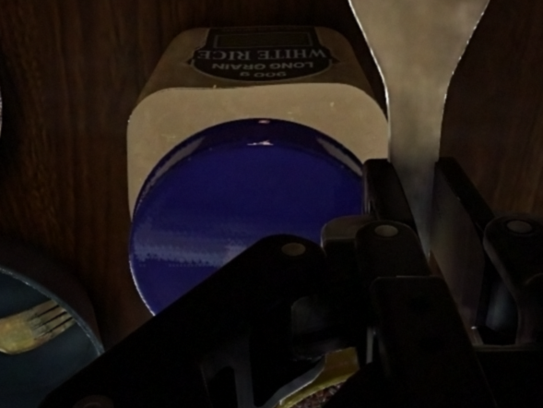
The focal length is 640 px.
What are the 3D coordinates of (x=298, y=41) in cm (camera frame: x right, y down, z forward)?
(1.3, -7.6, 30.2)

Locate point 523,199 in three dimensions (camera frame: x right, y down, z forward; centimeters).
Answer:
(15.3, -0.3, 39.1)

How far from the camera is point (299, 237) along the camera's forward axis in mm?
121

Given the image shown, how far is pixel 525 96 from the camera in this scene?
361 millimetres

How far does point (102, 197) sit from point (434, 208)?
0.268 m

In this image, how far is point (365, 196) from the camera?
159mm

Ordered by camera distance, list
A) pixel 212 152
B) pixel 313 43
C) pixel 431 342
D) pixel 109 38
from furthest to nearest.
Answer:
pixel 109 38 → pixel 313 43 → pixel 212 152 → pixel 431 342

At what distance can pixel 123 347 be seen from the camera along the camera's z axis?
0.309 ft

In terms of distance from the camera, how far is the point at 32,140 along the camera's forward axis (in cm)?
36.9

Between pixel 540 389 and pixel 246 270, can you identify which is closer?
pixel 540 389

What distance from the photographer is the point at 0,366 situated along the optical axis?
0.442 m

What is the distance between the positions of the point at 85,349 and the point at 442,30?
35.7 centimetres

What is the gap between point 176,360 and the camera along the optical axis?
0.091 meters

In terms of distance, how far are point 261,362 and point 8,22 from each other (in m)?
0.283

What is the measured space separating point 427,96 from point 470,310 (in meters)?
0.052

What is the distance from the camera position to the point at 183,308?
102 millimetres

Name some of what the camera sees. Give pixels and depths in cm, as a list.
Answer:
- cream utensil (16, 334): 39.1 cm

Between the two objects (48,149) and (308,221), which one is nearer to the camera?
(308,221)
